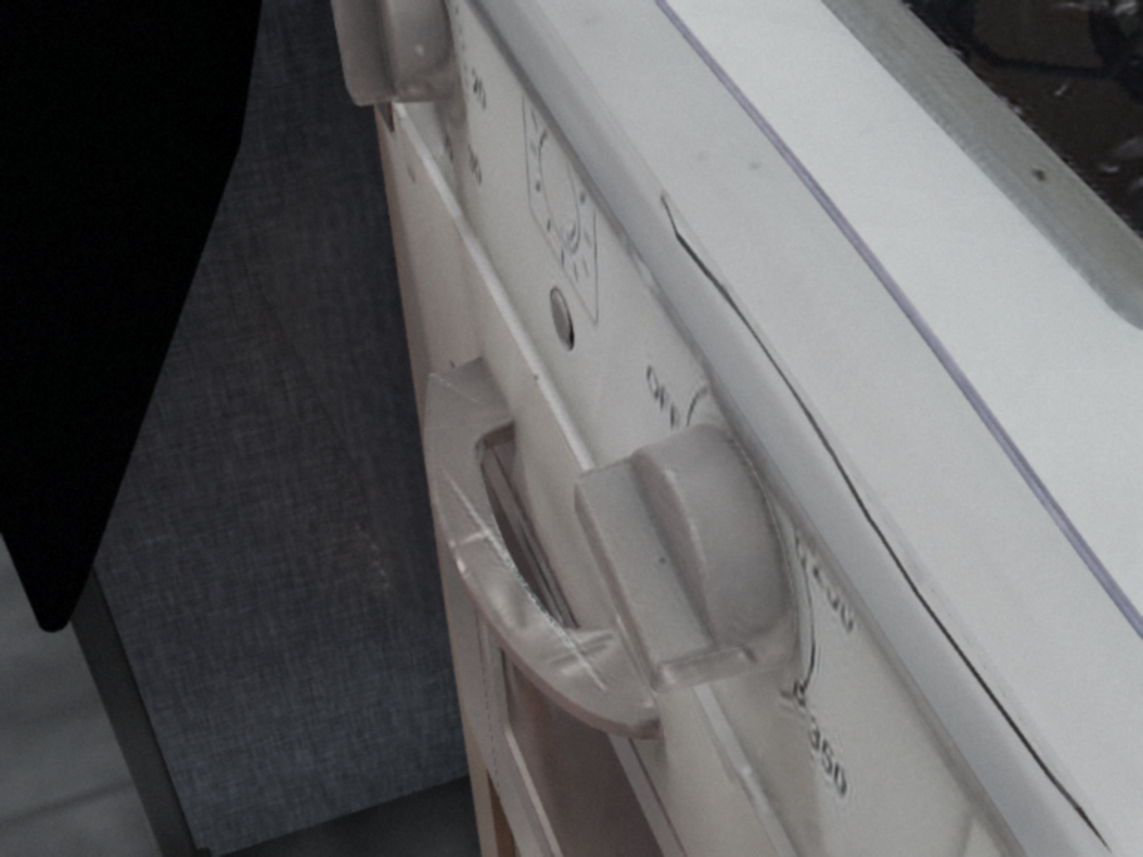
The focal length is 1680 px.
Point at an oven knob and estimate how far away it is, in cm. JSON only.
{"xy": [689, 601], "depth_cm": 26.6}
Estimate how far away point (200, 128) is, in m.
0.601
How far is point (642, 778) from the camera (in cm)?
38.5
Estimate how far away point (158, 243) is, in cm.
62.7
